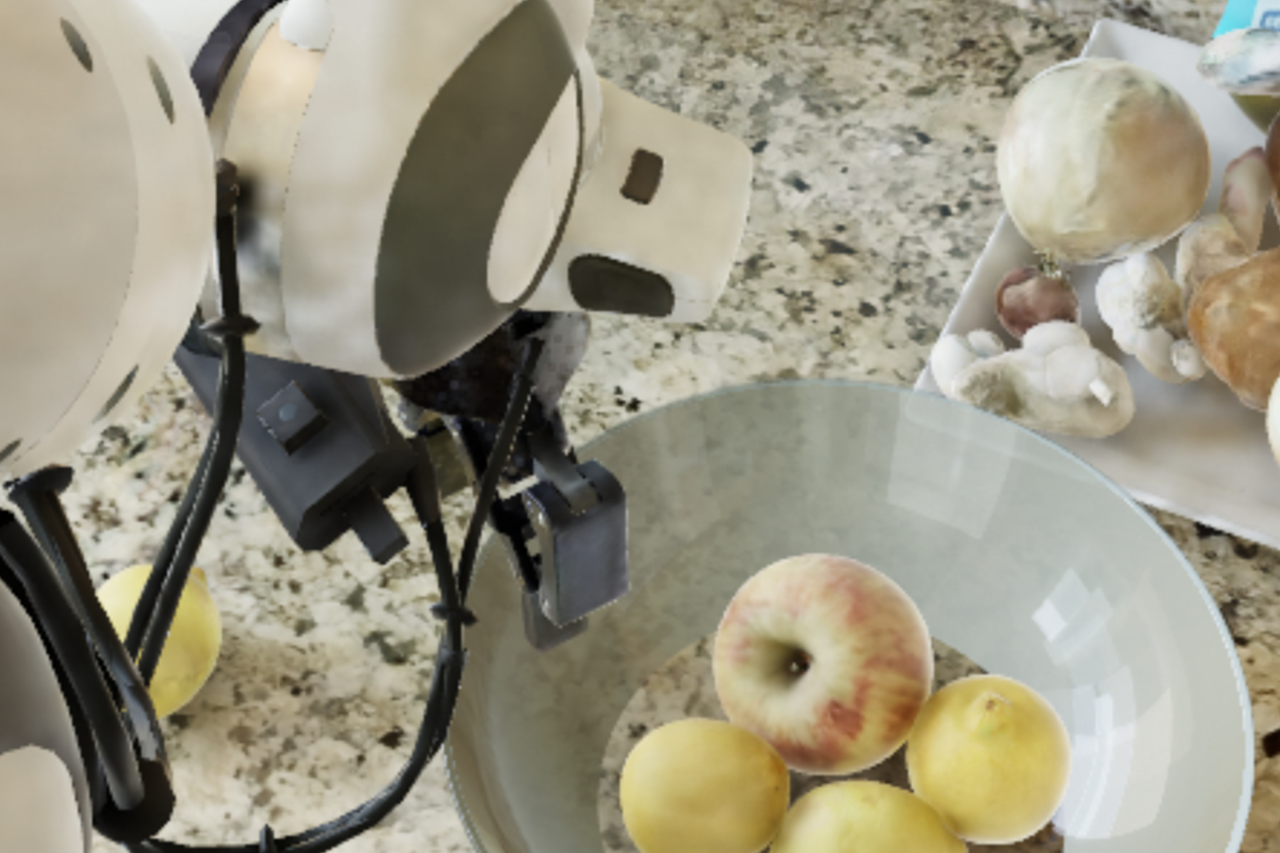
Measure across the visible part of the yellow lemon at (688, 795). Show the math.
True size ~ 6.3 cm
Endpoints: (620, 795), (789, 795)
Apparent size = 789 - 620 = 169 px
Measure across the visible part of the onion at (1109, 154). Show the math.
True size ~ 9.1 cm
Endpoints: (1000, 191), (1201, 124)
Apparent size = sqrt((1201 - 1000)**2 + (191 - 124)**2) = 212 px
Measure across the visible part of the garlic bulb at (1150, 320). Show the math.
True size ~ 5.8 cm
Endpoints: (1121, 262), (1181, 382)
Apparent size = sqrt((1181 - 1121)**2 + (382 - 262)**2) = 134 px
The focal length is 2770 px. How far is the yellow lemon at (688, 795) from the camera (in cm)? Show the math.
Distance = focal length * true size / apparent size = 2770 * 6.3 / 169 = 103.3 cm
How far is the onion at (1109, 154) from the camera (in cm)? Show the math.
Distance = focal length * true size / apparent size = 2770 * 9.1 / 212 = 118.9 cm
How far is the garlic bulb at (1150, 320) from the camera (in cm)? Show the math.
Distance = focal length * true size / apparent size = 2770 * 5.8 / 134 = 119.9 cm
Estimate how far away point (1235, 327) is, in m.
1.164
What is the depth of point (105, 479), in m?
1.208
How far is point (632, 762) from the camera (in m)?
1.036
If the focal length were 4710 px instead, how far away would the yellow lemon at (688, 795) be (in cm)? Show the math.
Distance = focal length * true size / apparent size = 4710 * 6.3 / 169 = 175.6 cm
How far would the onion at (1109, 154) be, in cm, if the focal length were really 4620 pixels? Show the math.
Distance = focal length * true size / apparent size = 4620 * 9.1 / 212 = 198.3 cm
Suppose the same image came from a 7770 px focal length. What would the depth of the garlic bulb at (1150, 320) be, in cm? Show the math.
Distance = focal length * true size / apparent size = 7770 * 5.8 / 134 = 336.3 cm
